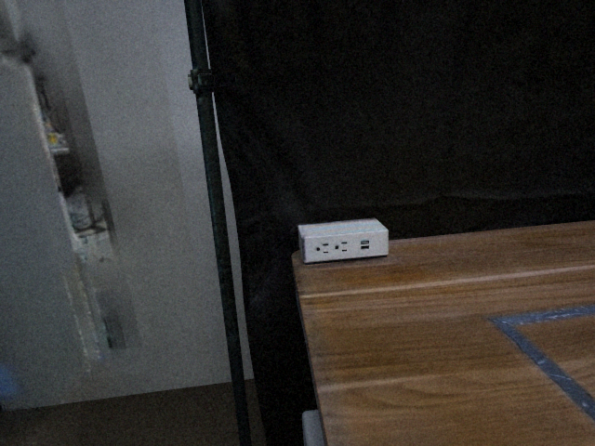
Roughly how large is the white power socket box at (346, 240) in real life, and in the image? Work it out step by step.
Real size ≈ 14.3 cm
Endpoints: (299, 245), (388, 237)
Apparent size = √((388 - 299)² + (245 - 237)²) = 89 px
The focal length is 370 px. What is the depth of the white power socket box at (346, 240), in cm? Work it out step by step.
Distance = focal length × real size / apparent size = 370 × 14.3 / 89 = 59.4 cm
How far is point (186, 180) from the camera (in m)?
1.299
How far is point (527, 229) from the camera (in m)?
0.686
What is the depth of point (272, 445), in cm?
73.3
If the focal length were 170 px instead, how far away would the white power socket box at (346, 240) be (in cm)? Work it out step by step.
Distance = focal length × real size / apparent size = 170 × 14.3 / 89 = 27.3 cm
